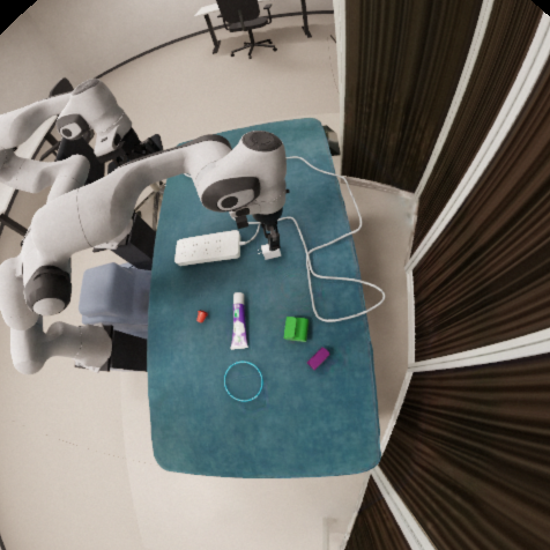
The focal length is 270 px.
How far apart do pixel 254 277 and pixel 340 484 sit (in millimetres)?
1164

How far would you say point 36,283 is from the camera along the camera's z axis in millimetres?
342

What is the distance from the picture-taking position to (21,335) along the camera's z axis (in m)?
0.479

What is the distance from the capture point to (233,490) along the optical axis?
113.2cm

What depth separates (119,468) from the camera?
4.089ft

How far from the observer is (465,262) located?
763mm

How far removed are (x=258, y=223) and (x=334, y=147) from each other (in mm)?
1300

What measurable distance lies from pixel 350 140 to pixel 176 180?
0.969 m

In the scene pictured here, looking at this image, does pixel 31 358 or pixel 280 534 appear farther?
pixel 280 534

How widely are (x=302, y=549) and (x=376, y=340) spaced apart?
51.17 inches

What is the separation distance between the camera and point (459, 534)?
0.280m

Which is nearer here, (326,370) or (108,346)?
(326,370)

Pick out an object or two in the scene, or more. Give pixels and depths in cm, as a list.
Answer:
- white power strip (229, 243): 86.6 cm

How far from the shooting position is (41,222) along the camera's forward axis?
32.0 centimetres

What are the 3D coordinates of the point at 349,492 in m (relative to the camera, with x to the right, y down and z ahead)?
(0.386, 1.125, 1.041)

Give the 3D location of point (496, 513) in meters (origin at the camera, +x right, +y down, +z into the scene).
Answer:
(0.421, 0.434, 0.233)

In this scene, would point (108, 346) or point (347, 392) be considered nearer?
point (347, 392)

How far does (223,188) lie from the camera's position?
44.7 cm
